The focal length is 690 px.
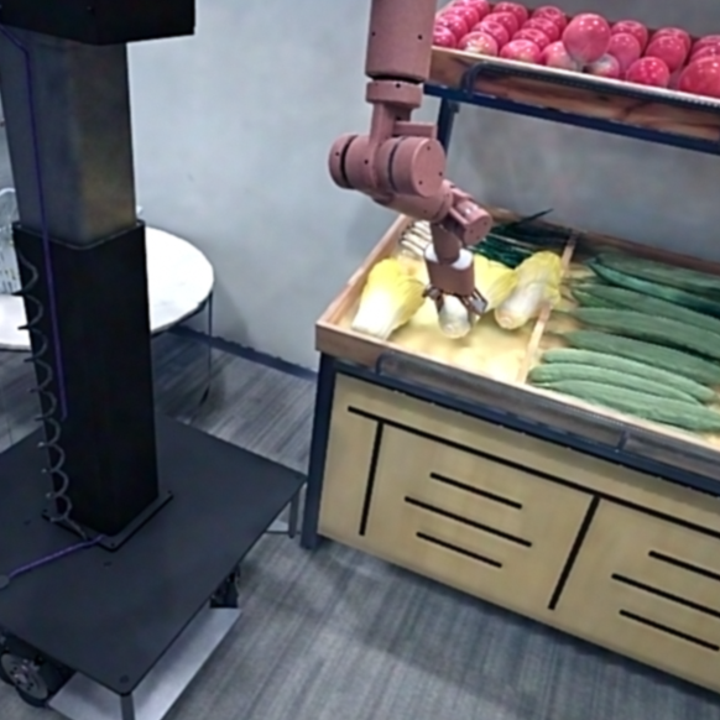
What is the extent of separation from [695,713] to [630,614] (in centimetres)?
28.1

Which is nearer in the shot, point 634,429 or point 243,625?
point 634,429

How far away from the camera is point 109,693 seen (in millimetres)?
1189

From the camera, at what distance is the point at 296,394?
88.61 inches

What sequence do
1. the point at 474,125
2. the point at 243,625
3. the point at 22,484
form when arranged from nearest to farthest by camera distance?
the point at 22,484 → the point at 243,625 → the point at 474,125

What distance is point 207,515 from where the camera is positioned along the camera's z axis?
1336mm

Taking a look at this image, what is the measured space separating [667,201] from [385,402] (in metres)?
0.863

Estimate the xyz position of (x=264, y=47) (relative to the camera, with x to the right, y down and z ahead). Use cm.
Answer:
(-25.8, -83.9, 186.0)

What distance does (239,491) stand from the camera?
140.0 centimetres

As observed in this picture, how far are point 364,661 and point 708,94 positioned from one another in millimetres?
1271

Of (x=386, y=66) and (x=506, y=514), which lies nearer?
(x=386, y=66)

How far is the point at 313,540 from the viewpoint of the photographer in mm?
1669

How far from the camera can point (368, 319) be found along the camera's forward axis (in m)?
1.335

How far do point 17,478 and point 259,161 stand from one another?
1118 mm

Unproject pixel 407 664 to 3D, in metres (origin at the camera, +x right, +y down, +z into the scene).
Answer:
(0.102, 0.651, 1.470)

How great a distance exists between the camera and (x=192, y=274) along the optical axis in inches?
80.33

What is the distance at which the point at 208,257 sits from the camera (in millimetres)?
2261
